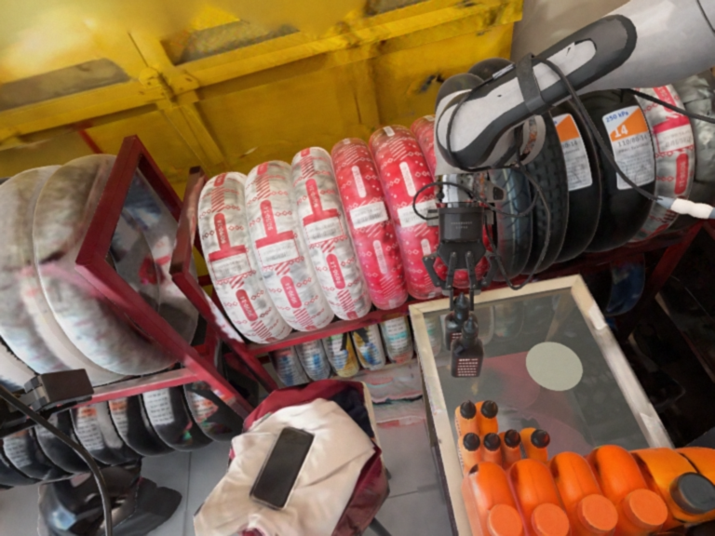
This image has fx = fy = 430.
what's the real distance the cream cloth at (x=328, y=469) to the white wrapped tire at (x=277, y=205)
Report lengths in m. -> 0.612 m
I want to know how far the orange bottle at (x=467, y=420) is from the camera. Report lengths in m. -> 0.691 m
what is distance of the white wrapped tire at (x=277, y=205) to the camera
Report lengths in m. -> 1.049 m
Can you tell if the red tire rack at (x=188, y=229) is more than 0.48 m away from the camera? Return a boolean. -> true
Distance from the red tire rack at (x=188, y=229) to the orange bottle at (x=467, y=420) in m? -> 0.806 m
